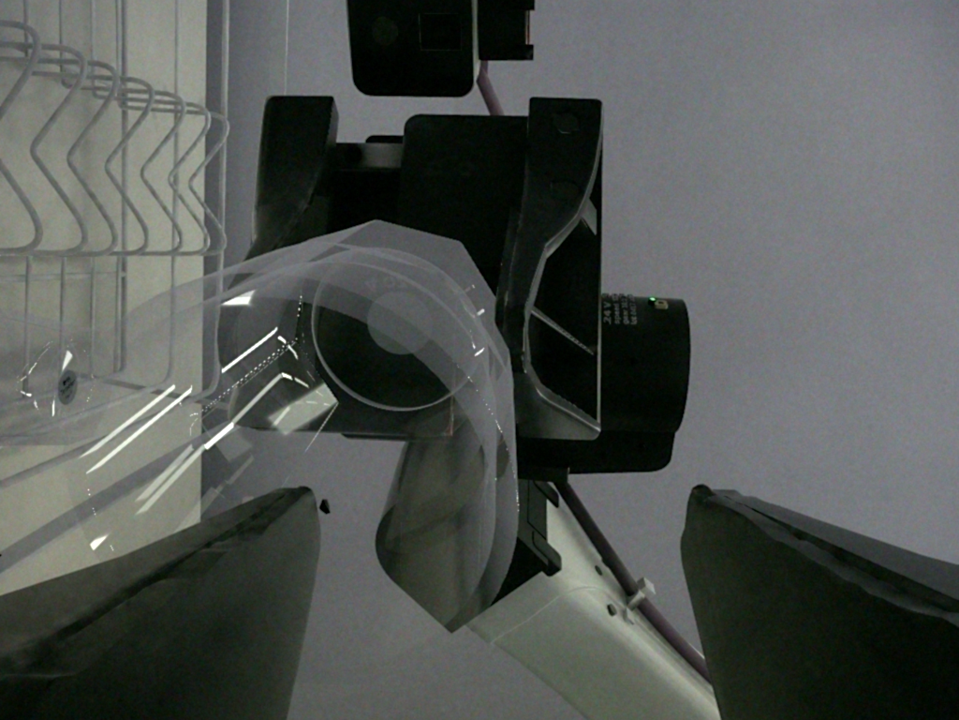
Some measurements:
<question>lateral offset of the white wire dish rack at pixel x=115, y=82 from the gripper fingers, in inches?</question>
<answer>6.2 inches left</answer>
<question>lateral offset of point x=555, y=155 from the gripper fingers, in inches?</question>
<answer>0.7 inches right</answer>
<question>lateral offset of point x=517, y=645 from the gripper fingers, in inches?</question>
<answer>0.6 inches right</answer>
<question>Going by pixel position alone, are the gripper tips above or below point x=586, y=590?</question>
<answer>above</answer>
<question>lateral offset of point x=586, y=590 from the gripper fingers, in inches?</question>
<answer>1.8 inches right</answer>
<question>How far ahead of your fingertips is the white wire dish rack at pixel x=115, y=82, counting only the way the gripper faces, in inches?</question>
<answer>10.7 inches</answer>
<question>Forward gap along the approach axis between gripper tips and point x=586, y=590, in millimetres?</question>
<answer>139 millimetres</answer>
